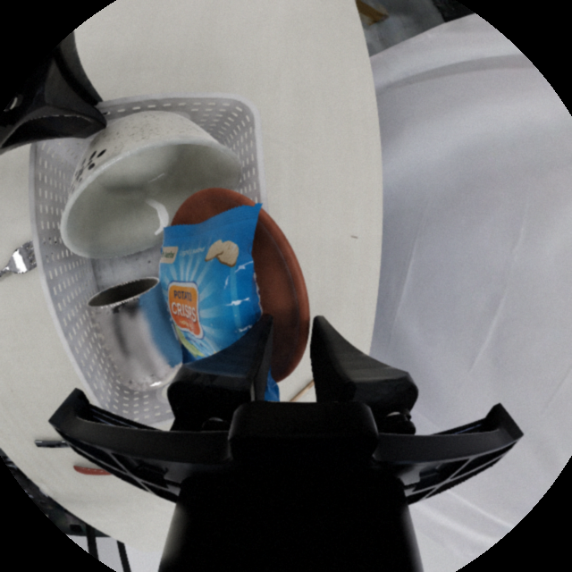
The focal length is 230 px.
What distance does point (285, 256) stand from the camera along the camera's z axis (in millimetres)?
111

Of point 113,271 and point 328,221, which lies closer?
point 113,271

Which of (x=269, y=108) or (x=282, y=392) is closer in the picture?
(x=269, y=108)

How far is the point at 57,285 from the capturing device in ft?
0.296

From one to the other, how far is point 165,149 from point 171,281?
102mm

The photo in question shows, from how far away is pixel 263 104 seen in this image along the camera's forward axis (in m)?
0.196

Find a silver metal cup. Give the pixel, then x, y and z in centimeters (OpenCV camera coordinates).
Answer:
[116, 321], at (-11.3, 2.4, 12.3)

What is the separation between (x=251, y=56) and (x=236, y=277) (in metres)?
0.267

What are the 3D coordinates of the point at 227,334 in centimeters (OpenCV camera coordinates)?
(-3.2, 2.7, 12.1)

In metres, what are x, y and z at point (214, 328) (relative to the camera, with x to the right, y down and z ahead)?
(-0.039, 0.024, 0.122)

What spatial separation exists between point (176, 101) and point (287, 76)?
0.190m

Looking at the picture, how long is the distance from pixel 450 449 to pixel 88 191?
220mm

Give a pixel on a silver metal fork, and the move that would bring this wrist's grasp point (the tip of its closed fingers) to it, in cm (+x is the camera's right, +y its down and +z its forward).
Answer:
(27, 266), offset (-24.3, -4.2, -1.1)

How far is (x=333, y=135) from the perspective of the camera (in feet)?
0.821

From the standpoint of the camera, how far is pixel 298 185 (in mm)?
245

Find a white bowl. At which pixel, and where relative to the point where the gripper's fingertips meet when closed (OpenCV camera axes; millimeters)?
[139,193], offset (-130, -104, 35)

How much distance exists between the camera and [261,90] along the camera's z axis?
0.189 metres

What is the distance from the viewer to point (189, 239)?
0.485ft

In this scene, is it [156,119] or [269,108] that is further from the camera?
[269,108]

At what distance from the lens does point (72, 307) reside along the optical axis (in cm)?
10.7
